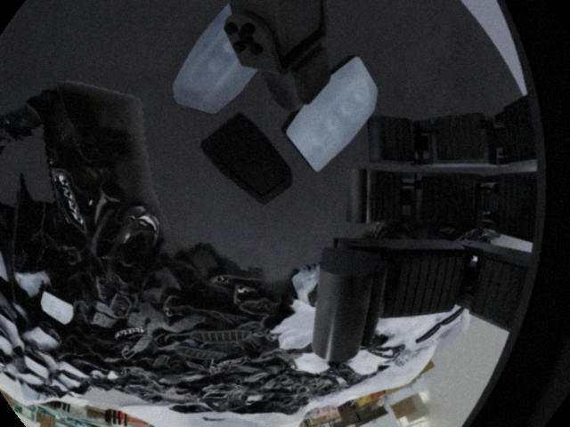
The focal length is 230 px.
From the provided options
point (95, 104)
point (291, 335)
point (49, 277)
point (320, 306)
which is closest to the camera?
point (320, 306)

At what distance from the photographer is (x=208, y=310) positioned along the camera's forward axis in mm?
167

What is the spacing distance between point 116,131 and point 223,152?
5.7 centimetres

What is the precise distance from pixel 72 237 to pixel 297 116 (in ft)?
0.500

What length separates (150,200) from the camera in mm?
117

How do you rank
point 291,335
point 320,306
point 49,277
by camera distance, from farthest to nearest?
1. point 291,335
2. point 49,277
3. point 320,306

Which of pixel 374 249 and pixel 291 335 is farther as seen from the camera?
pixel 291 335

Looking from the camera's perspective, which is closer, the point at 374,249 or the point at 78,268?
the point at 374,249

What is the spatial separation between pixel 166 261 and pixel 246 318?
81 mm

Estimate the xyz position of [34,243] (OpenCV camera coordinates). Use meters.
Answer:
(-0.181, 0.022, 0.095)

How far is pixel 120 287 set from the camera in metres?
0.123

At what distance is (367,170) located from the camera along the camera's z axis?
0.090m

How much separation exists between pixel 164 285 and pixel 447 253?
171 mm

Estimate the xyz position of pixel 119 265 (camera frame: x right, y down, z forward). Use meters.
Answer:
(-0.109, 0.034, 0.123)

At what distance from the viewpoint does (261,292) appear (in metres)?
0.171

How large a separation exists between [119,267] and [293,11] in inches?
6.43

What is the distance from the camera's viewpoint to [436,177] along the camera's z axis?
87 millimetres

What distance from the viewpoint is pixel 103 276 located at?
0.391ft

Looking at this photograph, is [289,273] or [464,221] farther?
[289,273]

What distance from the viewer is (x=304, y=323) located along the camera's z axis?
0.622 ft

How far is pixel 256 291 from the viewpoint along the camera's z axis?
0.169 m

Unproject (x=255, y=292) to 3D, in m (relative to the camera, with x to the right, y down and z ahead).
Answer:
(-0.023, 0.060, 0.168)

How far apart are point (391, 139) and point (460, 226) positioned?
0.172ft
